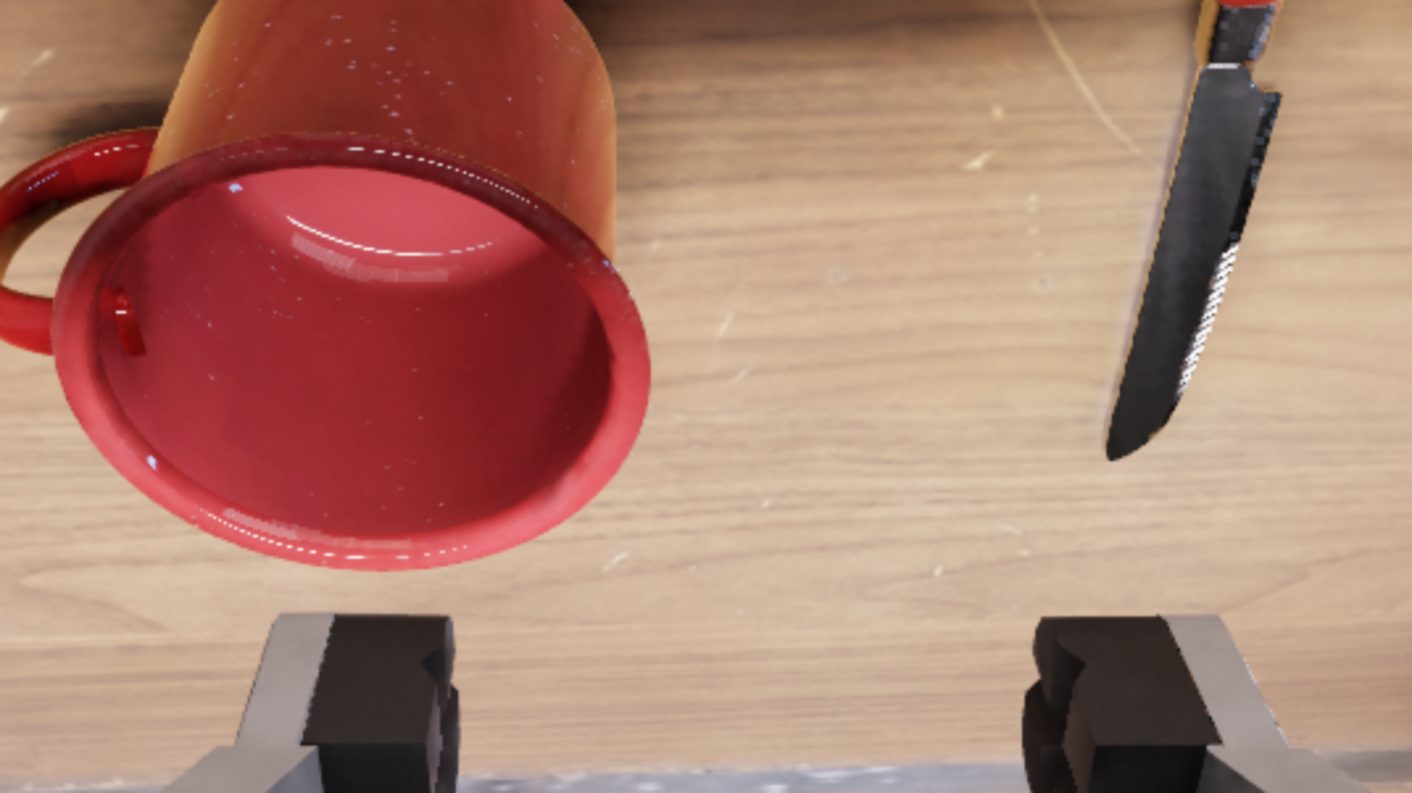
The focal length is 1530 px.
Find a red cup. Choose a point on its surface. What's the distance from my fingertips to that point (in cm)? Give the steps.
Where the fingertips would meet: pixel (741, 661), depth ≈ 13.5 cm
Red cup: pixel (364, 185), depth ≈ 31.1 cm
Ahead = object depth − fingertip depth = 31.1 − 13.5 = 17.6 cm
Right of the fingertips ≈ -6.4 cm
Down from the fingertips ≈ -5.3 cm
Total distance = √(ahead² + right² + down²) = √(17.6² + (-6.4)² + (-5.3)²) = 19.5 cm
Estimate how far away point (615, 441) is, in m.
0.25
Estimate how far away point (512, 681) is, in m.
0.42
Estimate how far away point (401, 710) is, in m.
0.12
